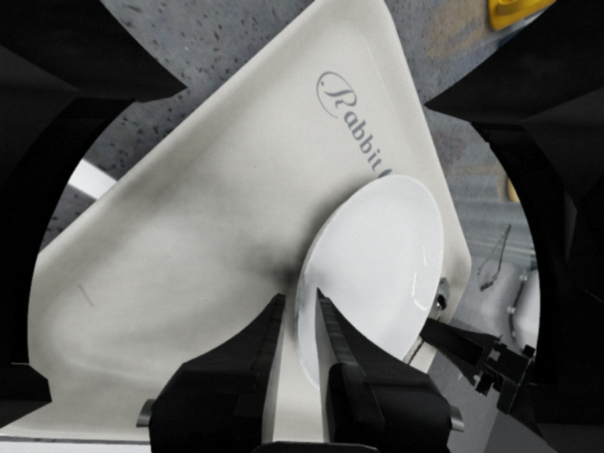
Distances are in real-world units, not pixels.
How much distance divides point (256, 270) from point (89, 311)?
0.075 meters

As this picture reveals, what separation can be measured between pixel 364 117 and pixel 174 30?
0.407 feet

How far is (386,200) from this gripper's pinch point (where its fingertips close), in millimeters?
119

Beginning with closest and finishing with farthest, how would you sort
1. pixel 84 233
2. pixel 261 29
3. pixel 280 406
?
pixel 84 233 < pixel 261 29 < pixel 280 406

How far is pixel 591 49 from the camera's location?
1.0 cm

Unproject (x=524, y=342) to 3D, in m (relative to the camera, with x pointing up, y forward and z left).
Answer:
(-0.398, 0.644, -0.764)

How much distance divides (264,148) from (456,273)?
1.132 feet

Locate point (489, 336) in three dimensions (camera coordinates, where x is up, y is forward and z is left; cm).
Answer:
(-11.4, 19.4, -19.4)

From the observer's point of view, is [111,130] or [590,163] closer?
[590,163]

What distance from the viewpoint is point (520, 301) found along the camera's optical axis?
609 mm

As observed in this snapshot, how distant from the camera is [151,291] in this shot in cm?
9.2

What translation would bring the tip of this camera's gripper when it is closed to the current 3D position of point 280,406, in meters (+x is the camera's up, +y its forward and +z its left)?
(-0.089, 0.030, 0.016)

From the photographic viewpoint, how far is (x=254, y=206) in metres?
0.113

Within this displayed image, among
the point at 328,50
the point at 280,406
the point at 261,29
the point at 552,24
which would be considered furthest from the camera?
the point at 280,406

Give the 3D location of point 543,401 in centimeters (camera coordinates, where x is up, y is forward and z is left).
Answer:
(-0.9, 1.0, -1.3)

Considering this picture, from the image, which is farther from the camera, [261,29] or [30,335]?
[261,29]

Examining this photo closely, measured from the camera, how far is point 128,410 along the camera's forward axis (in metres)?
0.086

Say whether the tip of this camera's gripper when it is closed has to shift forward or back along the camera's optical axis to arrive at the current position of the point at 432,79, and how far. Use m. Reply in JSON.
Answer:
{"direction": "forward", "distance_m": 0.074}

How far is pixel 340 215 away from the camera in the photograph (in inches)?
5.58

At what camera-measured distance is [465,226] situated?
0.977 ft

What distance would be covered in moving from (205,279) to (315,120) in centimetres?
12.0

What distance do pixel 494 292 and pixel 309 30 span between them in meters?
0.649

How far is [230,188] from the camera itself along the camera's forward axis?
4.10 inches

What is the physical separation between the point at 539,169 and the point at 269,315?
0.093 m

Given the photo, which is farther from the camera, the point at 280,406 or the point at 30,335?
the point at 280,406

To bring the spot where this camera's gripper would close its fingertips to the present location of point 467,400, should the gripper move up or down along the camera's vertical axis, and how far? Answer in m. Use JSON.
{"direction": "down", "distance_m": 0.402}

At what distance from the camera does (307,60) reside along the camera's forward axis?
0.378 ft
